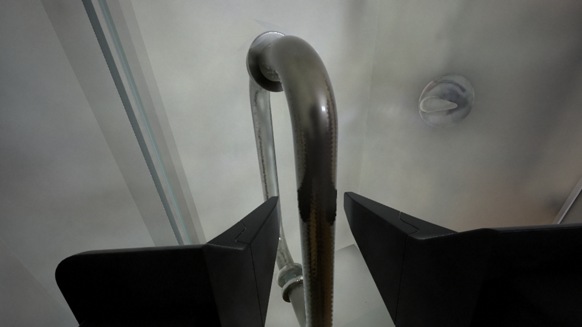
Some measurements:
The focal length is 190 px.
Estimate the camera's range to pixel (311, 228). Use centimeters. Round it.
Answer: approximately 9 cm
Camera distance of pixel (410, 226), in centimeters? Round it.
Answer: approximately 6 cm
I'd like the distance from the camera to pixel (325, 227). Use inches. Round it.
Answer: approximately 3 in
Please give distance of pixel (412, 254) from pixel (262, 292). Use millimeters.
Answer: approximately 50 mm
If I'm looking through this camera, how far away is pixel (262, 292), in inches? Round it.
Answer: approximately 3 in
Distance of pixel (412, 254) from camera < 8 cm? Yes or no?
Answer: yes
